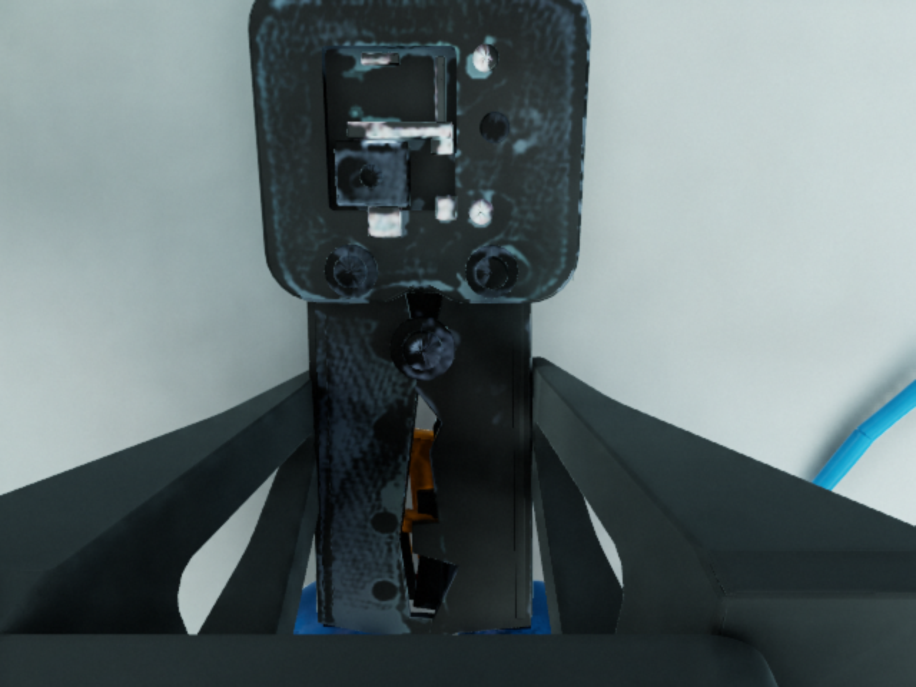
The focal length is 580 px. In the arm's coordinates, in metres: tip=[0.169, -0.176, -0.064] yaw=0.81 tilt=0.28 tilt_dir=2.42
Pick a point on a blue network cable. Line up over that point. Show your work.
Blue network cable: pixel (829, 477)
Where the gripper would land: (435, 346)
Error right in the picture ≈ 0.105 m
Error up in the picture ≈ -0.034 m
Picture right, in the arm's axes = (cos(yaw), sin(yaw)) = (cos(0.81), sin(0.81)) = (0.689, 0.724)
Picture up, in the arm's axes = (-sin(yaw), cos(yaw)) = (-0.724, 0.689)
Move = error right * picture right + error up * picture up = 0.105 * (0.689, 0.724) + (-0.034) * (-0.724, 0.689) = (0.097, 0.053) m
Goal = tip + move = (0.169, -0.176) + (0.097, 0.053) = (0.266, -0.123) m
Length of the move = sqrt(0.097^2 + 0.053^2) = 0.111 m
Lined up before the move (within 0.02 m)? 0.111 >= 0.02, so no
